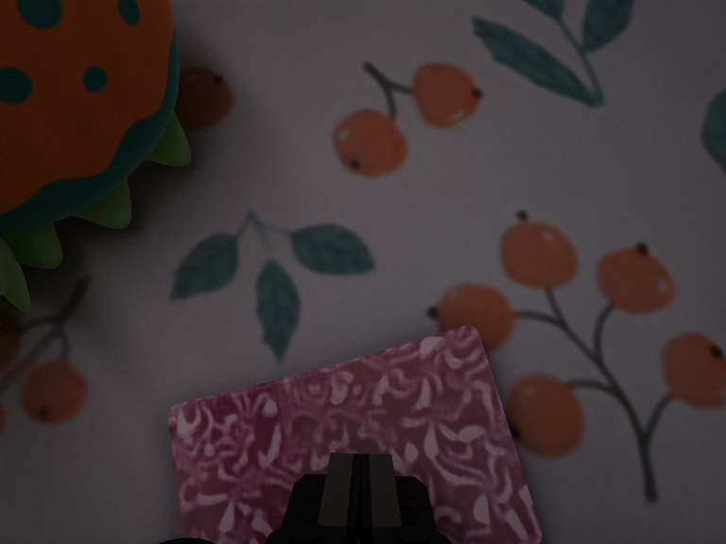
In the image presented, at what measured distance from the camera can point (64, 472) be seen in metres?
0.186

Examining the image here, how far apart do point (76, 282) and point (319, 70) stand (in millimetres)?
103

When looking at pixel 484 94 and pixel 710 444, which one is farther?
pixel 484 94

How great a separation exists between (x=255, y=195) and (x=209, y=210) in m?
0.015

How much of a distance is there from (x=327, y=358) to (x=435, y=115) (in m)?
0.084

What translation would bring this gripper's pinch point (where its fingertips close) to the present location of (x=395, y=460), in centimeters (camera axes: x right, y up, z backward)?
(0.9, 0.2, -3.0)

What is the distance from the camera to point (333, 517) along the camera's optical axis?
11.8 cm

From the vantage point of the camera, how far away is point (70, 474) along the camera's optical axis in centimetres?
18.5

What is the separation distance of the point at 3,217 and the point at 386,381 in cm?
10.7

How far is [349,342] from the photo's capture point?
19.2 cm

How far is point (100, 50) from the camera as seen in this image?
0.156m

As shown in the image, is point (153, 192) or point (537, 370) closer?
point (537, 370)

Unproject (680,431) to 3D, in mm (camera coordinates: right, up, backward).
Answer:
(82, -41, -176)

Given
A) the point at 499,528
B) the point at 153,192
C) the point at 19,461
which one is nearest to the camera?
the point at 499,528

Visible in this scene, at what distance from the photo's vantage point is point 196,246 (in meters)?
0.207

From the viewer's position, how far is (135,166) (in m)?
0.192

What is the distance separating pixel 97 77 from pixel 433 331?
0.351 feet

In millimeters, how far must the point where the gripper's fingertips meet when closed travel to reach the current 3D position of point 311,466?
34

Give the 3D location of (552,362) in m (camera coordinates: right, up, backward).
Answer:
(0.051, -0.024, -0.185)

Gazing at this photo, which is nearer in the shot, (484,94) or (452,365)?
(452,365)

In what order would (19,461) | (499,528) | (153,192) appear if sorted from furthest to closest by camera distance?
(153,192) > (19,461) > (499,528)

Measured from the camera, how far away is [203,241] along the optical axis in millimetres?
207

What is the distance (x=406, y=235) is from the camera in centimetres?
20.2

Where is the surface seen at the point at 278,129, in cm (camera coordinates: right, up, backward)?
(-2.7, 4.6, -21.9)

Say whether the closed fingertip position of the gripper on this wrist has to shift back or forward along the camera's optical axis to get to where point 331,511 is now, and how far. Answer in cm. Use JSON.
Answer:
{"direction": "back", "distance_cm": 2.6}

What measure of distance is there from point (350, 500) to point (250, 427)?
0.063 metres

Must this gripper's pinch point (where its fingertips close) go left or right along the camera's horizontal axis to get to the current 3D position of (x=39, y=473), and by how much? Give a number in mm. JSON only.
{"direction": "left", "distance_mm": 88}
